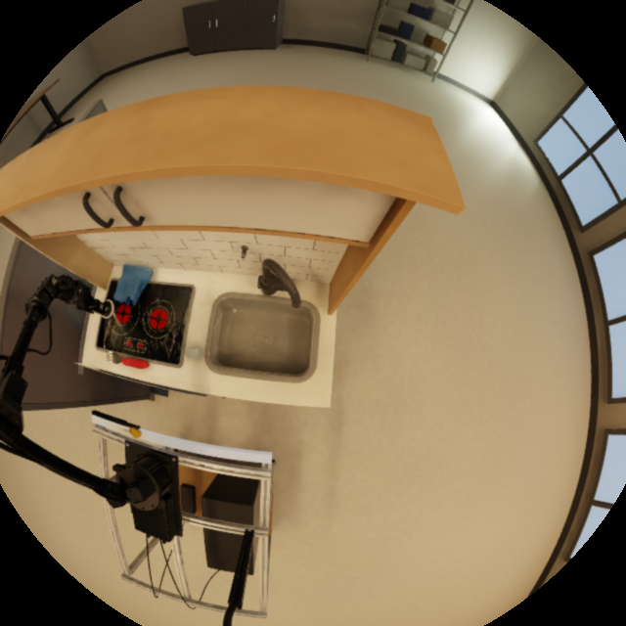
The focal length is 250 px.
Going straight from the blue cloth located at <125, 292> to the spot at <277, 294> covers 39.5 centimetres.
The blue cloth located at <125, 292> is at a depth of 49.3 centimetres.
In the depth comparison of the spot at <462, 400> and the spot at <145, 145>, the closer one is the spot at <145, 145>.
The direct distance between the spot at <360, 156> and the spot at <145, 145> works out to 14.6 centimetres.
